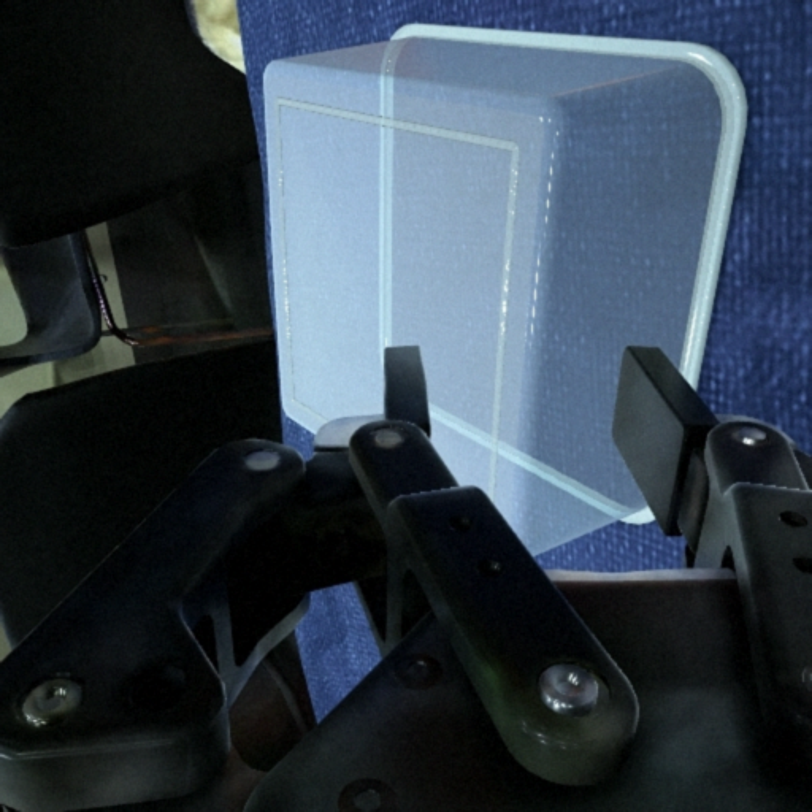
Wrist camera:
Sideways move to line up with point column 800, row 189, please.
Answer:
6.7 cm right.
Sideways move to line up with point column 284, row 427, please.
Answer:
7.4 cm left.
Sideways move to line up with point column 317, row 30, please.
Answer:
4.8 cm left.
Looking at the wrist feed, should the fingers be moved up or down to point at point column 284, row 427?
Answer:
Down.
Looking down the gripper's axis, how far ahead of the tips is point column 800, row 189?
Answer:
Roughly 3.2 cm.
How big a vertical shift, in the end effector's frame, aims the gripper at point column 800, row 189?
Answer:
3.4 cm up.
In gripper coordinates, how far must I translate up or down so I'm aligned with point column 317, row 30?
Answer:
6.0 cm up.
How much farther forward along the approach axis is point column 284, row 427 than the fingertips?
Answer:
Roughly 20.5 cm.
